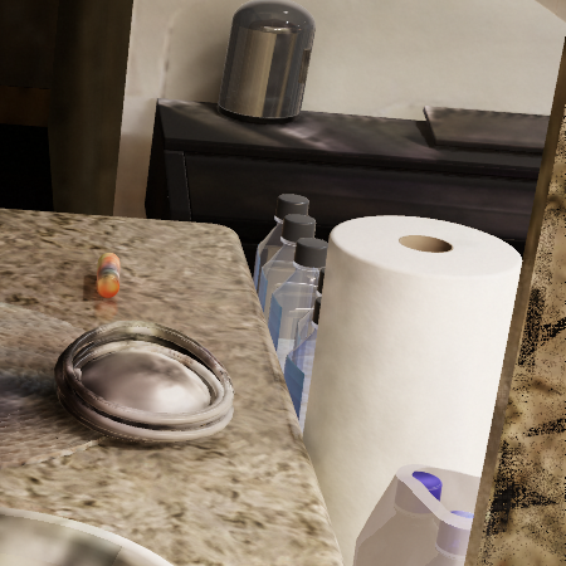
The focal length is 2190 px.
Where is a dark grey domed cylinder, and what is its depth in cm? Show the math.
Position in the image: (258, 89)
Edges: (225, 54), (308, 67)
Size in the image = sqrt((308 - 225)**2 + (67 - 54)**2) = 84 px
True size ~ 12.4 cm
Depth = focal length * true size / size in the image = 2190 * 12.4 / 84 = 323.3 cm
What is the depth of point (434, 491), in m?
1.500
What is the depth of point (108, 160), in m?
3.632
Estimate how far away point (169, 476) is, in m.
1.621
